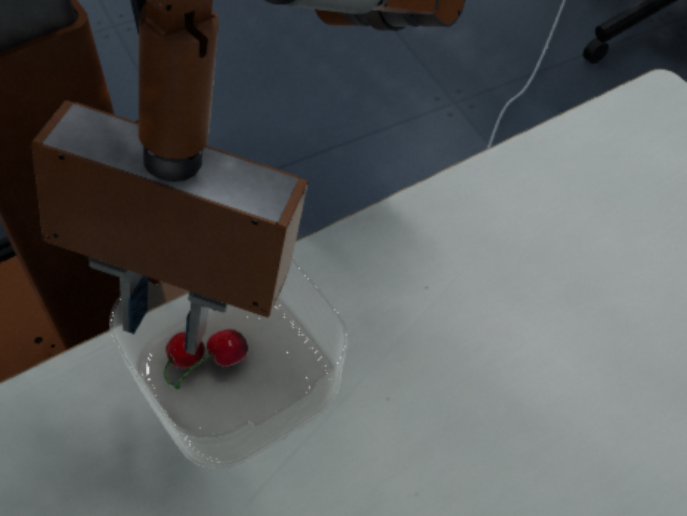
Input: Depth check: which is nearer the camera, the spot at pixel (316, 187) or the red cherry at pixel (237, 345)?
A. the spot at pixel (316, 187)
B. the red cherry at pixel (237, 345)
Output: B.
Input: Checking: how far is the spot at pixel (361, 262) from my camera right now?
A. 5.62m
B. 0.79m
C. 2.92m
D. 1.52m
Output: B.
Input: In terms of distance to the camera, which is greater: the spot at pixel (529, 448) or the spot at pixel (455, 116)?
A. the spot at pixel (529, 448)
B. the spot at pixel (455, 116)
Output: B.
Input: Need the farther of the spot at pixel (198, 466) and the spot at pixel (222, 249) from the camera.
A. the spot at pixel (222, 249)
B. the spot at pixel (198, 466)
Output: B.
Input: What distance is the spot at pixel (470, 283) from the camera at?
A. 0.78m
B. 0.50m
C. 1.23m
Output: A.
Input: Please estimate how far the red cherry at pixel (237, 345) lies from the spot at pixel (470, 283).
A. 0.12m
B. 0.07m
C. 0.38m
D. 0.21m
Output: D.
